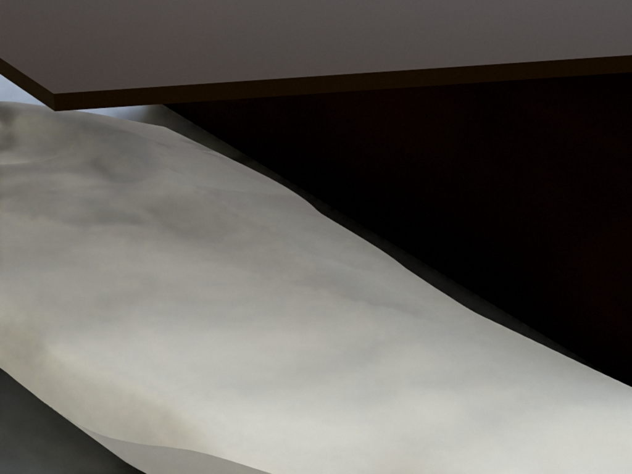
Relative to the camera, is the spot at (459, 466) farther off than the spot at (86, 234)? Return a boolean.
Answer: false
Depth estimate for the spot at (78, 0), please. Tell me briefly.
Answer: Roughly 483 millimetres from the viewpoint.
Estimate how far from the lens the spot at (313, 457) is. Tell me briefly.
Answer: Its depth is about 474 millimetres.
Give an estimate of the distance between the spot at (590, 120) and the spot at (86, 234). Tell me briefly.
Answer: approx 132 millimetres
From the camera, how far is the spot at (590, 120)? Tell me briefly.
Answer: 524 millimetres or so.
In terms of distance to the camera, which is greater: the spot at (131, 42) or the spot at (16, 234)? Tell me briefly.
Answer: The spot at (16, 234) is further away.
